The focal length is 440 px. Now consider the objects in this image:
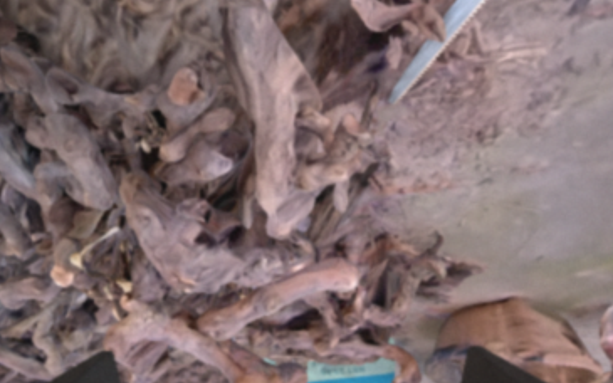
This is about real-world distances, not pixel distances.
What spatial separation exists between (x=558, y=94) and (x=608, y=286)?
86.1 centimetres

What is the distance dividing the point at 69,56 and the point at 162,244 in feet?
0.898

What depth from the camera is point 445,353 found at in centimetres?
129.6

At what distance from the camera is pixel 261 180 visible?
47.9cm

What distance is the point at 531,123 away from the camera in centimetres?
78.6

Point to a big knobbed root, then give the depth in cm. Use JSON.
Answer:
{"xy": [140, 336], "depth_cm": 53.4}

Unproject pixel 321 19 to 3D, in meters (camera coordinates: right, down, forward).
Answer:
(0.018, -0.219, 0.593)

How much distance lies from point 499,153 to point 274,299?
54.7 cm

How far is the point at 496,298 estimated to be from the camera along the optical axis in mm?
1368

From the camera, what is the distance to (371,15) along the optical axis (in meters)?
0.533

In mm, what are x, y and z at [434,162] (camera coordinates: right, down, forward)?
(241, -52, 856)

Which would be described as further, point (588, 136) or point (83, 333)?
point (83, 333)

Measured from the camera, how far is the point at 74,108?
0.613 meters

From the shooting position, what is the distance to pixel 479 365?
10.2 centimetres

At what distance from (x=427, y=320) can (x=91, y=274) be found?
1243 millimetres

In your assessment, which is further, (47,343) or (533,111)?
(47,343)

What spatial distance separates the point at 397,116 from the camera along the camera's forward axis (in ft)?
2.493

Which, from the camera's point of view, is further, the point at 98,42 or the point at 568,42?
the point at 568,42

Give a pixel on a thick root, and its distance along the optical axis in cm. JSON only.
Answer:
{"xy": [219, 328], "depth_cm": 51.9}
